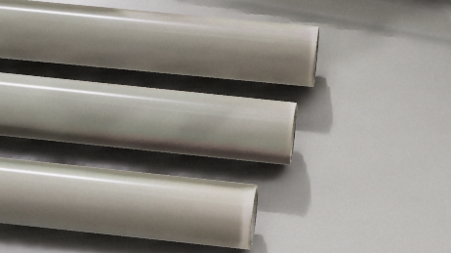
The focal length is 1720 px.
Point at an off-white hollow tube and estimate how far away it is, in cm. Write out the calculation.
Location: (119, 198)
Opposite edges: (25, 225), (32, 161)
Size in the image = √((32 - 25)² + (225 - 161)²) = 64 px
Actual size ≈ 2.6 cm
Depth = focal length · actual size / size in the image = 1720 · 2.6 / 64 = 69.9 cm
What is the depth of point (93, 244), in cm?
70.5
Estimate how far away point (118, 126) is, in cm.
71.6
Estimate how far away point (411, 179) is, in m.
0.733
